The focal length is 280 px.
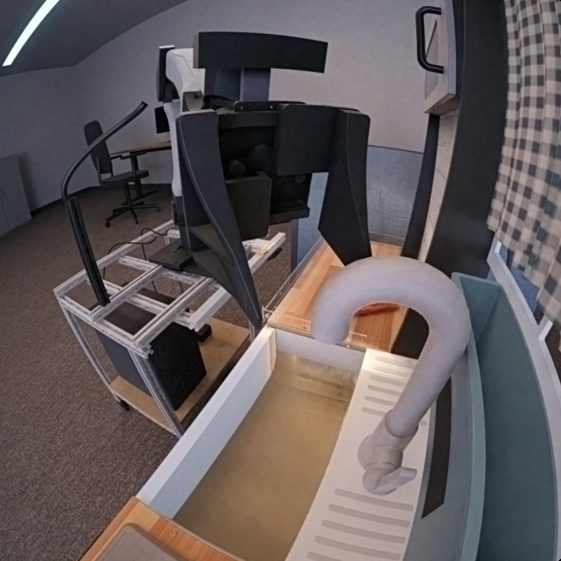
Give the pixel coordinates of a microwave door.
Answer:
[431,55]

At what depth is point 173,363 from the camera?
613mm

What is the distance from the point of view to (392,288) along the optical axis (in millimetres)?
136

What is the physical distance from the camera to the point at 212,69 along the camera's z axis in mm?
175

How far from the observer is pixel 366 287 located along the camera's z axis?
0.143 metres

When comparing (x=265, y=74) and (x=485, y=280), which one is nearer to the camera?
(x=265, y=74)

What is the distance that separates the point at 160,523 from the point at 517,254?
385mm

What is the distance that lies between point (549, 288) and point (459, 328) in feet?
0.203

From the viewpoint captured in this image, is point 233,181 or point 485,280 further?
point 485,280

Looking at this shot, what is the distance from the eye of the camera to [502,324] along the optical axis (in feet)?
0.598

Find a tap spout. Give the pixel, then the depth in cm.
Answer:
(338, 296), 15.4 cm

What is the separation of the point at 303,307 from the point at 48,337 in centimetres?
143.3

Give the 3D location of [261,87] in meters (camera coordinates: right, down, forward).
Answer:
(-0.013, -0.141, 0.167)

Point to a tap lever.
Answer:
[387,482]

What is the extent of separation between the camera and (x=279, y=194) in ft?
0.699

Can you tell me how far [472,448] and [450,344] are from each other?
0.206 ft

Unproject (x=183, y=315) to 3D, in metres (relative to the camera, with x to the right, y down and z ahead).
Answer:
(-0.183, 0.067, 0.494)

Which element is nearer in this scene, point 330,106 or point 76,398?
point 330,106

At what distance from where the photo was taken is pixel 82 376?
90.9cm

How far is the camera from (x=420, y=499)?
154 millimetres
